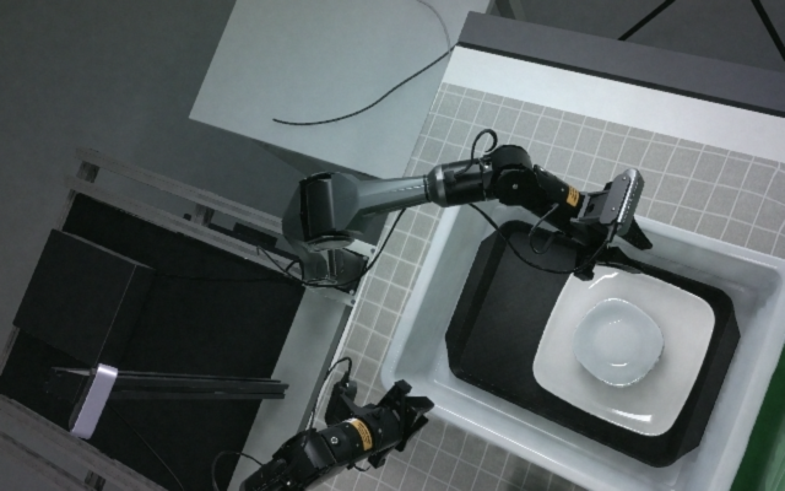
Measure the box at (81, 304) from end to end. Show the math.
Real span ≈ 23.6 cm
Edge pixels: (62, 350), (105, 248)
Apparent span = √((105 - 62)² + (350 - 248)²) = 111 px
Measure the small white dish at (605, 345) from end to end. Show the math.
Real span ≈ 12.6 cm
Edge pixels: (587, 312), (647, 372)
Apparent span = √((647 - 587)² + (372 - 312)²) = 85 px
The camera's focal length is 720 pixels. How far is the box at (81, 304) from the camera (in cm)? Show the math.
Depth = focal length · real span / apparent span = 720 · 23.6 / 111 = 153.1 cm
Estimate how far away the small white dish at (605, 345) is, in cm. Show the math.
Depth = focal length · real span / apparent span = 720 · 12.6 / 85 = 106.7 cm
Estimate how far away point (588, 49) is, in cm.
129.1
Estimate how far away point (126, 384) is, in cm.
97.0
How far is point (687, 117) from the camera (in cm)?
120.7
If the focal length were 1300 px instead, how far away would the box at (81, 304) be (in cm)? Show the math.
Depth = focal length · real span / apparent span = 1300 · 23.6 / 111 = 276.4 cm
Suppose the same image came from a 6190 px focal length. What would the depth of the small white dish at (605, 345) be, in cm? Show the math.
Depth = focal length · real span / apparent span = 6190 · 12.6 / 85 = 917.6 cm
